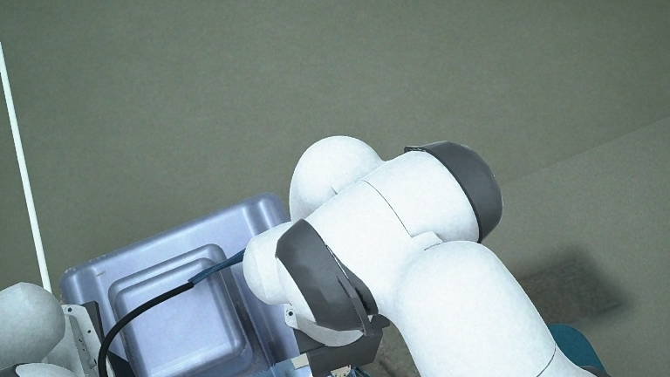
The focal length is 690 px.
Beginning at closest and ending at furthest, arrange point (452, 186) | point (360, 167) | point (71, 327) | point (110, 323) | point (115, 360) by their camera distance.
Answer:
1. point (452, 186)
2. point (360, 167)
3. point (71, 327)
4. point (115, 360)
5. point (110, 323)

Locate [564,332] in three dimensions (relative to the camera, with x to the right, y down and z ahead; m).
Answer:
(0.417, 0.263, 1.259)

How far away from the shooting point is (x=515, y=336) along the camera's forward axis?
51.6cm

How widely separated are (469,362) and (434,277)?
6.8cm

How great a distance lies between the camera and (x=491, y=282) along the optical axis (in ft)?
1.71

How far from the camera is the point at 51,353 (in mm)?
1061

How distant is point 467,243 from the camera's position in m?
0.55

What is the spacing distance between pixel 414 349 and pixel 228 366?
79.4 cm

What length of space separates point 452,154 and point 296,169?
167 mm

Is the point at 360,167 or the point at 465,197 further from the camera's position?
the point at 360,167

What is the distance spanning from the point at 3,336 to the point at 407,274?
54.6 cm

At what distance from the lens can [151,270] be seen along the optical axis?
1.35 meters

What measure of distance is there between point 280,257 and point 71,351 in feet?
2.29

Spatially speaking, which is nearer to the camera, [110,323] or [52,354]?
[52,354]

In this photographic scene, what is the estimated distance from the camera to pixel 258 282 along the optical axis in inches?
35.49

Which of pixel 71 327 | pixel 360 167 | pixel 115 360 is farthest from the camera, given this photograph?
pixel 115 360

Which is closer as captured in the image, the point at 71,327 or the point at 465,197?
the point at 465,197

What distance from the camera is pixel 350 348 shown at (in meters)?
1.29

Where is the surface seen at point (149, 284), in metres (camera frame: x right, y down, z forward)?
(-0.339, 0.176, 1.262)

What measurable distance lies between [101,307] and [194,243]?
0.849 feet

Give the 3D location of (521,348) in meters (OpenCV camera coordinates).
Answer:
(0.139, 0.120, 0.516)

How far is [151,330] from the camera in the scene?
1229 mm

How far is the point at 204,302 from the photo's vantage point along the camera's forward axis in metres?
1.25
